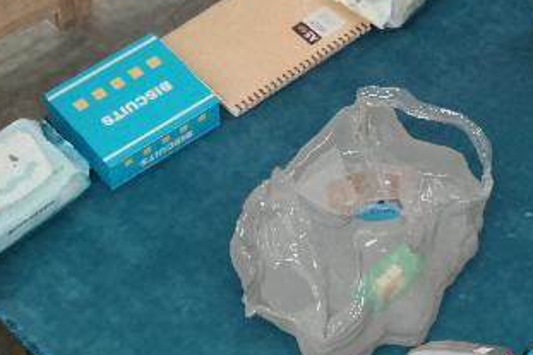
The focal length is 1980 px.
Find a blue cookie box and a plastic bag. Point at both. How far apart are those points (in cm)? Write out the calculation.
Blue cookie box: pixel (143, 107), depth ≈ 235.4 cm
Plastic bag: pixel (304, 235), depth ≈ 208.3 cm
Offset in the image plane ≈ 23.7 cm
Depth offset = 235.4 - 208.3 = 27.1 cm
Straight-line distance = sqrt(offset in the image plane^2 + depth offset^2) = sqrt(23.7^2 + 27.1^2) = 36.0 cm
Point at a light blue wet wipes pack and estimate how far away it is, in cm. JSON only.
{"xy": [0, 194], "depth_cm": 226.2}
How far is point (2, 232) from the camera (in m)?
2.243
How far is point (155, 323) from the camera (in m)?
2.210
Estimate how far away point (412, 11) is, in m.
2.499
